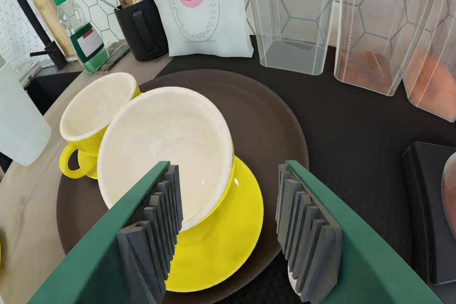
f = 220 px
Question: The gripper should point straight at the plastic measuring pitcher located at 6,120. How far must it move in each in-plane direction? Report lengths in cm.
Answer: left 33.0 centimetres, then up 3.8 centimetres

Question: For a student exercise: find the displacement, in the gripper frame, from the fingertips to the white coffee bag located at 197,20. Report lengths in cm.
Answer: left 4.0 centimetres, then up 15.1 centimetres, then forward 24.7 centimetres

Question: Does the end effector have to travel left to line up with the point at 390,142? Write 1 for yes and 0 for no.
Answer: 0

